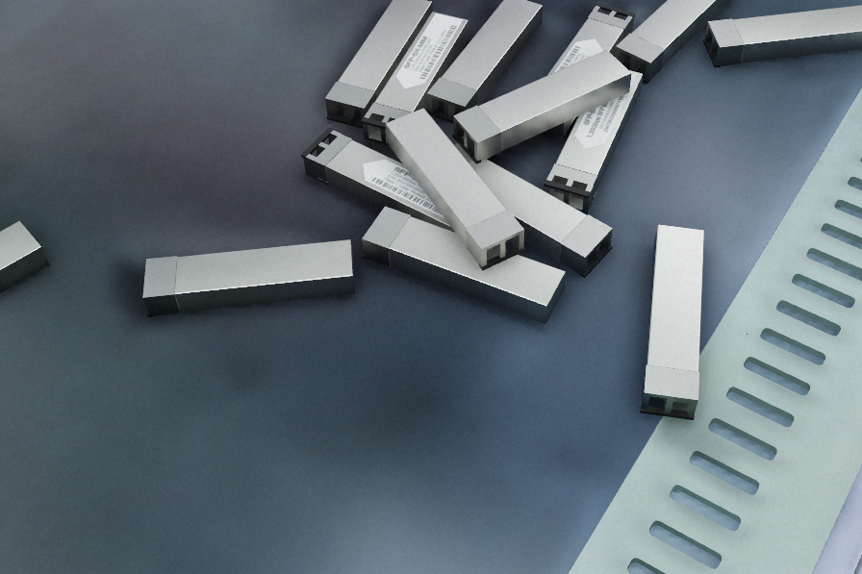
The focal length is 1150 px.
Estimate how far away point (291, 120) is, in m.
0.368
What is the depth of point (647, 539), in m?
0.274
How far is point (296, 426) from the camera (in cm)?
29.4
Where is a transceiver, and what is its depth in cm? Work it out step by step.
Location: (580, 183)
Opposite edges: (573, 126), (617, 145)
Apparent span = sqrt((617 - 573)^2 + (145 - 126)^2) = 48 px
Actual span ≈ 1.5 cm
Depth = focal length * actual span / apparent span = 1150 * 1.5 / 48 = 35.9 cm
